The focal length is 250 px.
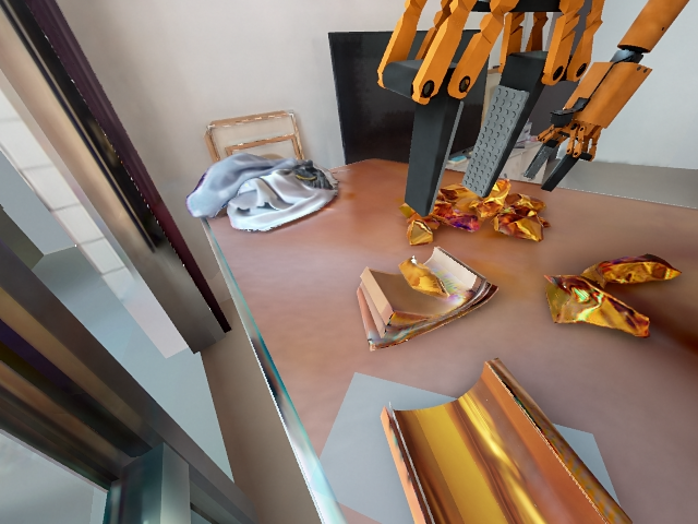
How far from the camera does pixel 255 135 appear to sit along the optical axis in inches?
52.92

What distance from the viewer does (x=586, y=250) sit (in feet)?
1.383

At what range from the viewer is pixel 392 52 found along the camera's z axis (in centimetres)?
11.2

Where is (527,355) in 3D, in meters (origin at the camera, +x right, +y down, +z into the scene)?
(0.194, 0.101, 0.277)

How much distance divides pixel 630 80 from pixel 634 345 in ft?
1.293

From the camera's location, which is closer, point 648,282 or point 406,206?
point 648,282

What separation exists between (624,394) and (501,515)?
0.565ft

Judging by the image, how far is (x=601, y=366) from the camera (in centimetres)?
25.8

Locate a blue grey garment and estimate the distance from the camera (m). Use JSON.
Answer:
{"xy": [243, 165], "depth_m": 0.781}

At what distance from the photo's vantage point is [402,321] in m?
0.306

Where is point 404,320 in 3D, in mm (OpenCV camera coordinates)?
(66, 70, 306)

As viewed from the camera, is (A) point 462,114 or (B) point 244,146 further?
(A) point 462,114

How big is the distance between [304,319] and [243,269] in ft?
0.683

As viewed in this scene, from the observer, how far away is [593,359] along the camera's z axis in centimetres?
26.5

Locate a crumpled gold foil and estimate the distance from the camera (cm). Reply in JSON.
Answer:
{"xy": [578, 298], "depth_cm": 29.7}

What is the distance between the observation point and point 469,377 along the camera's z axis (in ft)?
0.867

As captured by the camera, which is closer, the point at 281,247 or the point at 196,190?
the point at 281,247

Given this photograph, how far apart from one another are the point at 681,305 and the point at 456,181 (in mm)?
571

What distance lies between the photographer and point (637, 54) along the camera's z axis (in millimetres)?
381
